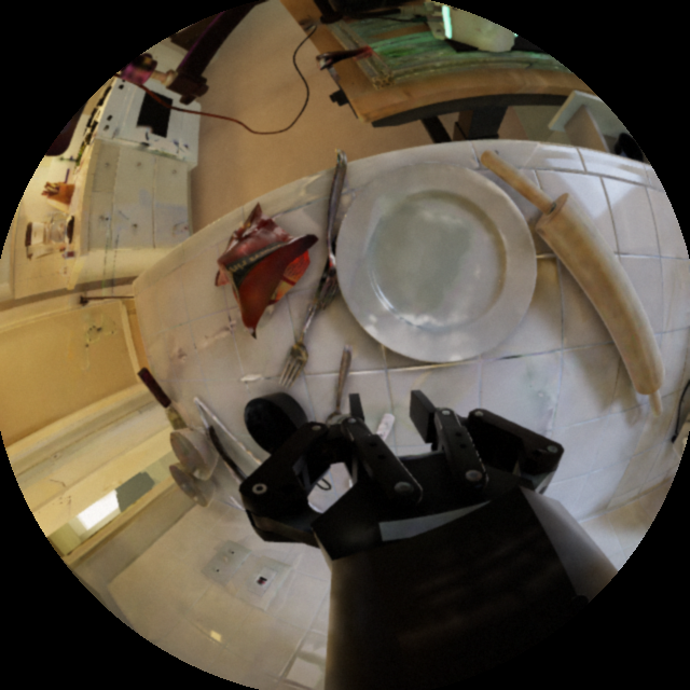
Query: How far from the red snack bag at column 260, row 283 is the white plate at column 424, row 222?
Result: The segment joining the white plate at column 424, row 222 and the red snack bag at column 260, row 283 has a length of 183 mm.
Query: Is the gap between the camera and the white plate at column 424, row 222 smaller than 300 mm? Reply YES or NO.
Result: YES
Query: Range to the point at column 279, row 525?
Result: From the viewpoint of this photo, the point at column 279, row 525 is 66 mm away.
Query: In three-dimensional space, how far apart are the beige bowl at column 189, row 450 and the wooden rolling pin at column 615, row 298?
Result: Between the beige bowl at column 189, row 450 and the wooden rolling pin at column 615, row 298, the distance is 779 mm.
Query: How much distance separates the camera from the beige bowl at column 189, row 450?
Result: The depth of the beige bowl at column 189, row 450 is 463 mm.
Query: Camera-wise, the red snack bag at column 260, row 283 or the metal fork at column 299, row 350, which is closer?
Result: For the red snack bag at column 260, row 283 versus the metal fork at column 299, row 350, closer to the camera is the red snack bag.
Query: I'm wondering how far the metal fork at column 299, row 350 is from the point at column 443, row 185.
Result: The straight-line distance between the point at column 443, row 185 and the metal fork at column 299, row 350 is 260 mm.
